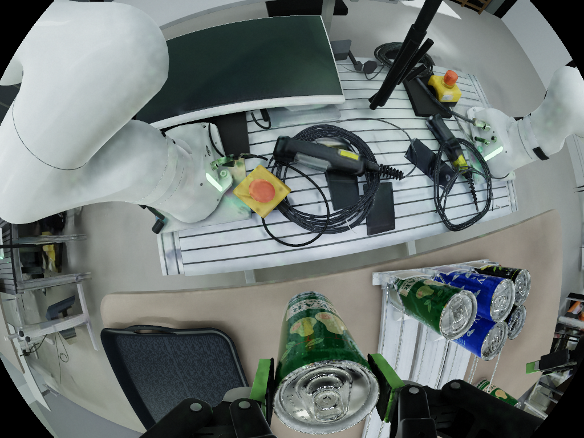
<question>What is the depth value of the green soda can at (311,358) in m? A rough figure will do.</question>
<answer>0.09m</answer>
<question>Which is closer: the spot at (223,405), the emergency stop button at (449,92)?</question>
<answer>the spot at (223,405)</answer>
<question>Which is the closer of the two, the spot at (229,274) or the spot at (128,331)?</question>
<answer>the spot at (128,331)</answer>
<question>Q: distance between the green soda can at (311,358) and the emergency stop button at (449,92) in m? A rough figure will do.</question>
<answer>0.65m</answer>
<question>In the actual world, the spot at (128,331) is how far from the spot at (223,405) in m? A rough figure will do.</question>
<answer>0.34m</answer>
